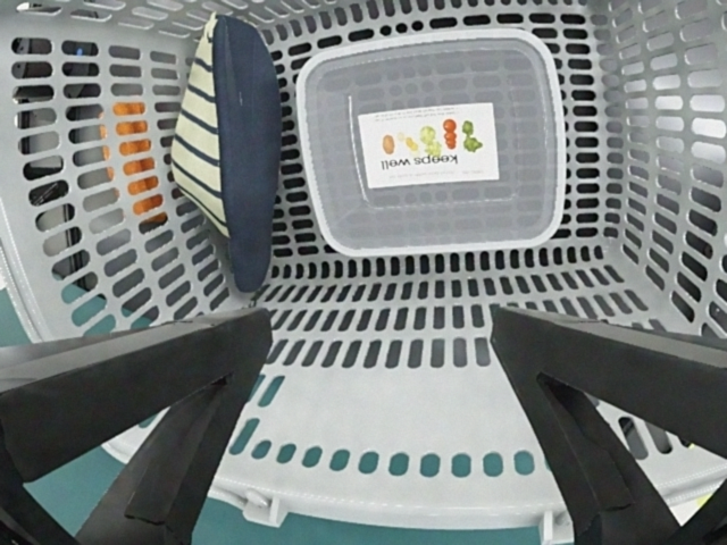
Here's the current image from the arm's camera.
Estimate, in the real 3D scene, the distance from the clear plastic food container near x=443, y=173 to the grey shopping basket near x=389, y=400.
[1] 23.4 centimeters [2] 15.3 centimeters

2

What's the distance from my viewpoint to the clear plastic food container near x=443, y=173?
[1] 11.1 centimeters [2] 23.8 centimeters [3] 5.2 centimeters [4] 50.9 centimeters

2

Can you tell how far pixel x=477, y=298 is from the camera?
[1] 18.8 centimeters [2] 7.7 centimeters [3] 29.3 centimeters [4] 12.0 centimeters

3

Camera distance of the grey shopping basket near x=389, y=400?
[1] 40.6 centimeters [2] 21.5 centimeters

2

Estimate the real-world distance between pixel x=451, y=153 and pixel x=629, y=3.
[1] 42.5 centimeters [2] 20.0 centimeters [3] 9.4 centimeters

2

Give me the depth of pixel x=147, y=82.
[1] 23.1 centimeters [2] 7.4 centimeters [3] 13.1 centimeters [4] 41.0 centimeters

1

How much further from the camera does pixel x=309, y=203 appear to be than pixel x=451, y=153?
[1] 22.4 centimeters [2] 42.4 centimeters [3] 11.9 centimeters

3

